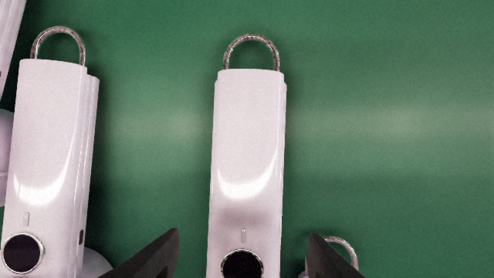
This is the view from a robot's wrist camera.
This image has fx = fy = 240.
Q: how far do my fingers have to go to hit the fan located at (246, 163), each way
(in mm) Use signs: + is right and up and forward.
A: [0, 26, 25]
Q: Tell me if the spot at (302, 35) is further right than the fingers. (Y/N)
A: Y
Q: how far is the spot at (488, 74) off the gripper centerline, left or right, in mm? Use signs: + is right.
A: 140
Q: Are you pointing at the spot at (34, 234) closely enough that the miss is under 50 millimetres? (Y/N)
A: N
Q: Along the line the hand is pointing, how far ahead of the fingertips does the spot at (488, 74) lie, in mm?
A: 69
Q: Along the gripper's forward direction, how far do the fingertips have left to the spot at (302, 35), in mm?
A: 74
